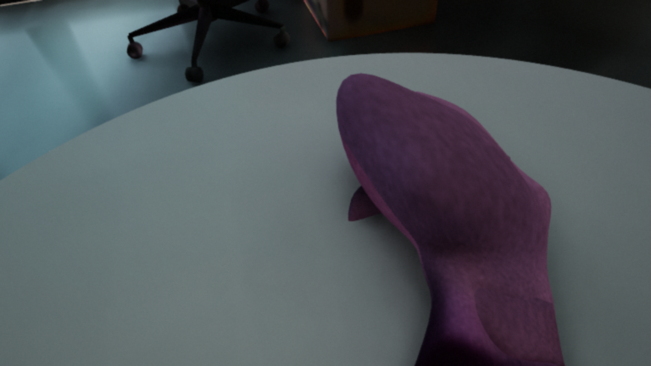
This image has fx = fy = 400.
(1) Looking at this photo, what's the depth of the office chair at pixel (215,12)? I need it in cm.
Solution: The camera is 168.0 cm from the office chair at pixel (215,12).
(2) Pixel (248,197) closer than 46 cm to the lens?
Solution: Yes
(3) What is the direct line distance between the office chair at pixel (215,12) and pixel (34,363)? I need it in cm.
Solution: Around 176.1 cm, point to point.
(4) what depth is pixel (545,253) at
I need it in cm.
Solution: 13.8 cm from the camera.
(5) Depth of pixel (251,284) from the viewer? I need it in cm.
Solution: It's 16.4 cm away.
